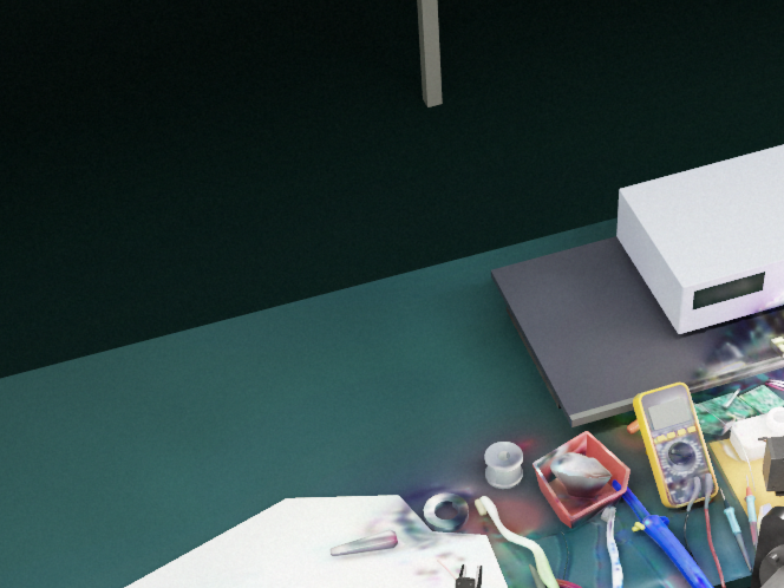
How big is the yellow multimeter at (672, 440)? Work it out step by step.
True span ≈ 18.4 cm
Endpoints: (657, 388), (692, 504)
Span in pixels = √((692 - 657)² + (504 - 388)²) = 121 px
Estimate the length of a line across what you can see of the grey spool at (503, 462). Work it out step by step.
True span ≈ 7.4 cm
Endpoints: (503, 441), (503, 488)
Span in pixels = 488 - 441 = 47 px
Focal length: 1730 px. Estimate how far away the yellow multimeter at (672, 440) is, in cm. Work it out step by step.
Distance from the camera = focal length · true span / span in pixels = 1730 · 18.4 / 121 = 263.1 cm
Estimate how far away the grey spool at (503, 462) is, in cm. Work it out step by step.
Distance from the camera = focal length · true span / span in pixels = 1730 · 7.4 / 47 = 272.4 cm
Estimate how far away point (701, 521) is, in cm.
265.1
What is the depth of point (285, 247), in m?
4.186
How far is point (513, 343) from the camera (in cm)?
293.5
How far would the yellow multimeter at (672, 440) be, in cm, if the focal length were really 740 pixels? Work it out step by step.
Distance from the camera = focal length · true span / span in pixels = 740 · 18.4 / 121 = 112.5 cm
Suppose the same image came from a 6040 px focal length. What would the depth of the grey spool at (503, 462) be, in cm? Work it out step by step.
Distance from the camera = focal length · true span / span in pixels = 6040 · 7.4 / 47 = 951.0 cm
